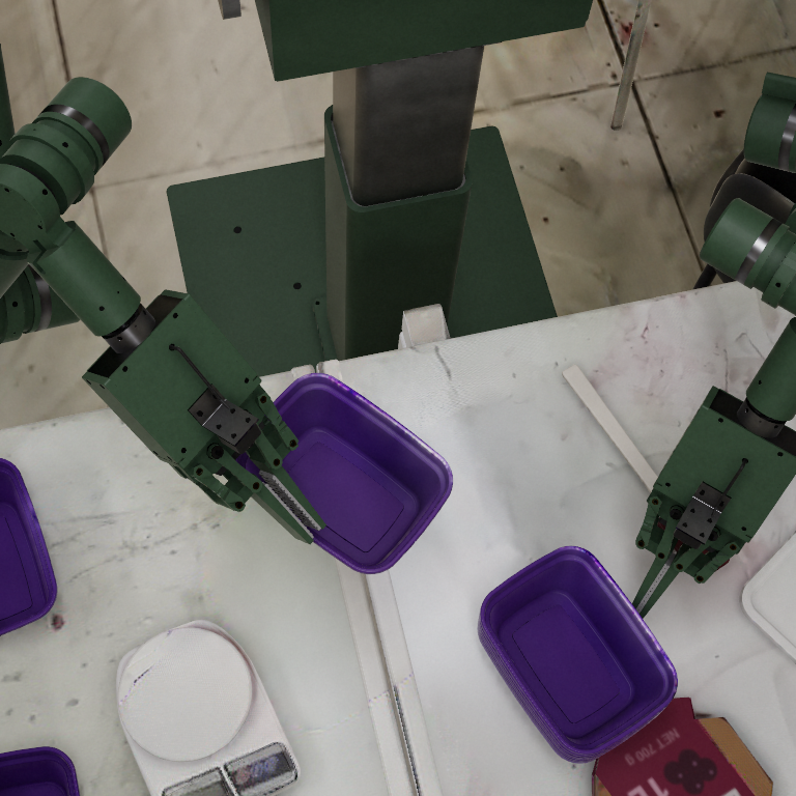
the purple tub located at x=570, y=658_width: 0.13 meters
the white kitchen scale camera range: 1.27 meters
